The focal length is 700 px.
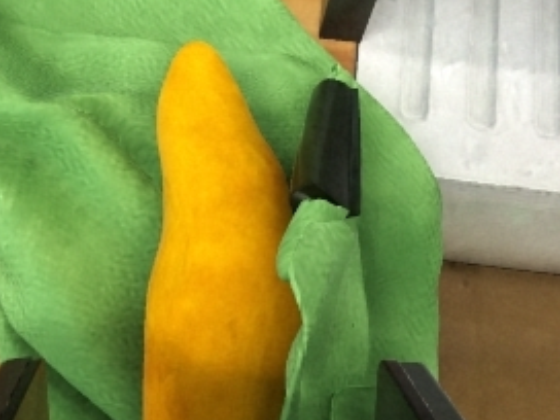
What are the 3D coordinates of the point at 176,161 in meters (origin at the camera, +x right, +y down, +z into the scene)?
(-0.023, -0.011, 0.153)

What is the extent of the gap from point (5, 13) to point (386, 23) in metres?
0.107

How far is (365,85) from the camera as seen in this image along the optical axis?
0.199 m

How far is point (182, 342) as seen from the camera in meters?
0.133

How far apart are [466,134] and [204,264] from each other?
0.092 meters

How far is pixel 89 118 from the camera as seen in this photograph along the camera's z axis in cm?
16.3

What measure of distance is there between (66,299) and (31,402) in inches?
2.12

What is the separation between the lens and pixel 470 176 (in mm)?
194

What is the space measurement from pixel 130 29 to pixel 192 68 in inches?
1.69

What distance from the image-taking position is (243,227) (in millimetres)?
144

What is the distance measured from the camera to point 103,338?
0.155m

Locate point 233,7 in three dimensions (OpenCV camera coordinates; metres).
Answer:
(-0.013, -0.057, 0.198)

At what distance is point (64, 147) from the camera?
0.159 meters

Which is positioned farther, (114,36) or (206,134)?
(114,36)

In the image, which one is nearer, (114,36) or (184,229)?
(184,229)

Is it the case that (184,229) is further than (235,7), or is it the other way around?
(235,7)

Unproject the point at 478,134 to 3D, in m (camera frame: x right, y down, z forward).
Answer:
(0.053, -0.020, 0.198)

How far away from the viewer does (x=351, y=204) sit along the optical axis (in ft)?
0.461

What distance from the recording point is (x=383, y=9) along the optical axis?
0.673 feet

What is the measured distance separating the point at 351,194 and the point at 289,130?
45mm

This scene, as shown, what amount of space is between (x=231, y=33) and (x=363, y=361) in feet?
0.324
